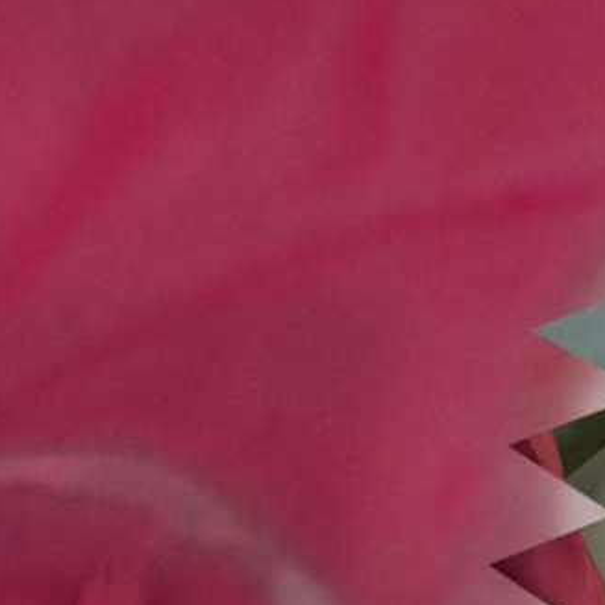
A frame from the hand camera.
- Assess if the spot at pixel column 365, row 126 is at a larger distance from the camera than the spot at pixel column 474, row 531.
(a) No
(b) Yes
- a
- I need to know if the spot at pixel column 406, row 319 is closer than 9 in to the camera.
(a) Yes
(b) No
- a
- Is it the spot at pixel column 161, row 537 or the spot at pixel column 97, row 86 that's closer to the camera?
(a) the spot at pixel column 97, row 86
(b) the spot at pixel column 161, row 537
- a
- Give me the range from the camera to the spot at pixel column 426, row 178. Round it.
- 4 in
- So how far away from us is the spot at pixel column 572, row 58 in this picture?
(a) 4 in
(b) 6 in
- a
